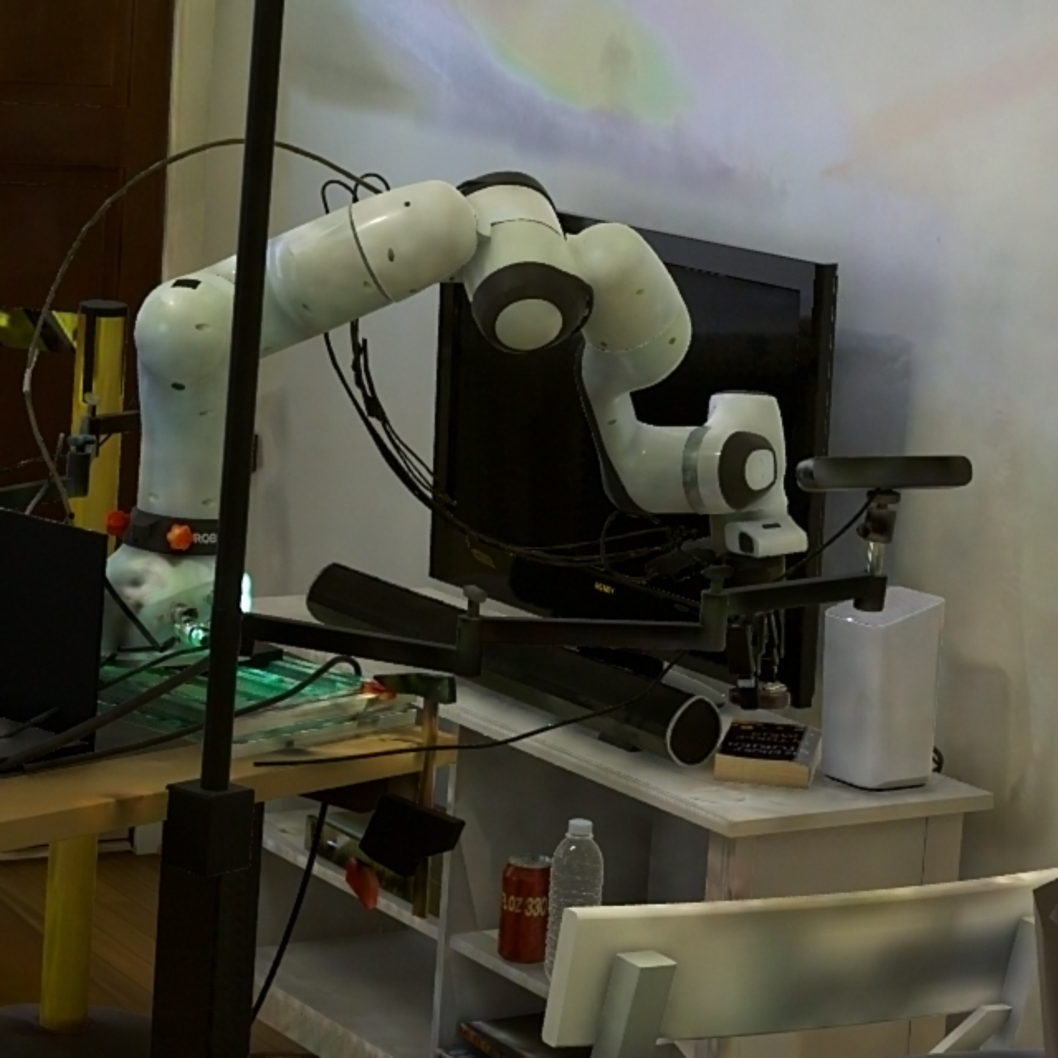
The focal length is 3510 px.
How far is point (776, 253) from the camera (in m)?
4.045
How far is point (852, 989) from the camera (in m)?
2.397
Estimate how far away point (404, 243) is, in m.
3.521
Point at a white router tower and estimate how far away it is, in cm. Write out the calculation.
Position in the image: (901, 648)
Edges: (823, 684), (937, 693)
Apparent size = sqrt((937 - 823)^2 + (693 - 684)^2) = 114 px
Actual size ≈ 12.6 cm
Depth = focal length * actual size / apparent size = 3510 * 12.6 / 114 = 387.9 cm
